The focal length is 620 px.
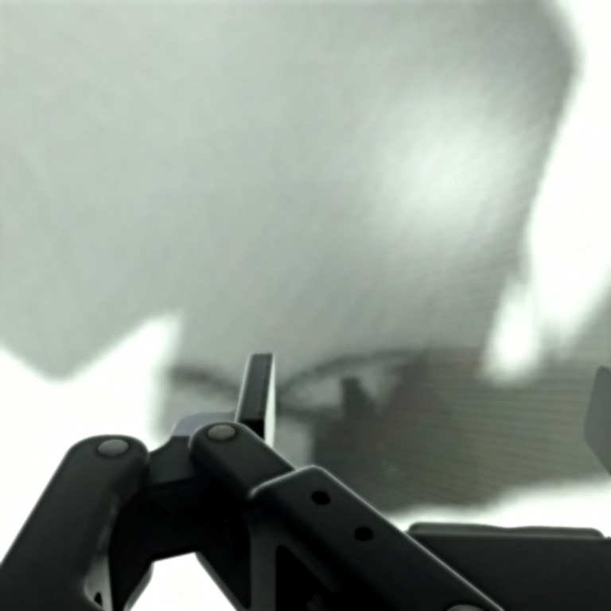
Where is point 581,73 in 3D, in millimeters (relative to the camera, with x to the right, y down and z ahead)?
(94, -79, 212)

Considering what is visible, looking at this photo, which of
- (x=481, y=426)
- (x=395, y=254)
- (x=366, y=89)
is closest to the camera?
(x=366, y=89)

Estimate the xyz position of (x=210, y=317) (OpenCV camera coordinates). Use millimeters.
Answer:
(-38, 5, 247)

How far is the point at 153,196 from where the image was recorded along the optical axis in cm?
23.0

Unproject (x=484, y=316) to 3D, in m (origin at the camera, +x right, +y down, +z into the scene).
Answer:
(0.071, 0.004, 0.245)

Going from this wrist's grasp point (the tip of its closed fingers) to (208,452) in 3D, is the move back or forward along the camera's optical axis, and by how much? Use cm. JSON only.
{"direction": "back", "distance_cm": 6.2}

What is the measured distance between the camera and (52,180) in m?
0.23

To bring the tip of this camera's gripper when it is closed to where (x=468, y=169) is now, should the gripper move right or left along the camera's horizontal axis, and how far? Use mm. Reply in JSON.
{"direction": "right", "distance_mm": 26}

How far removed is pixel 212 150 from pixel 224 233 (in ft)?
0.10

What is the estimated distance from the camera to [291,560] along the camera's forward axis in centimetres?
9.3

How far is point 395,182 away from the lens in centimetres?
22.7

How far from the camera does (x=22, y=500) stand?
0.920ft

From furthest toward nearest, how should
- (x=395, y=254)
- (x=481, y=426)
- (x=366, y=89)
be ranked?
1. (x=481, y=426)
2. (x=395, y=254)
3. (x=366, y=89)

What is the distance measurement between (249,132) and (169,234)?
0.160 feet

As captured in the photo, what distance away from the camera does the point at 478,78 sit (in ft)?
0.70

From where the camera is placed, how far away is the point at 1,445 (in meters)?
0.27

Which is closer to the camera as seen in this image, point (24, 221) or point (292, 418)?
point (24, 221)

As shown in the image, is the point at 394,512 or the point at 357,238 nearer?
the point at 357,238

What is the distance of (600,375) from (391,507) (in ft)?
0.49

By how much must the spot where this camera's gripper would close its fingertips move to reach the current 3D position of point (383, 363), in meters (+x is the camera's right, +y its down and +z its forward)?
(-0.001, 0.004, 0.083)

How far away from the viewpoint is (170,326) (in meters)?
0.25

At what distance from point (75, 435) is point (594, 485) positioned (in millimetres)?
227

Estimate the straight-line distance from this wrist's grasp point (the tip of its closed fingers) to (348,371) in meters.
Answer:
0.09

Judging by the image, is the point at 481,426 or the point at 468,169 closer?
the point at 468,169

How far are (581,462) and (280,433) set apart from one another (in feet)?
0.43

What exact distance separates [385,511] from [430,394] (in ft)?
0.20

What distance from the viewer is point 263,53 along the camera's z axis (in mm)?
212
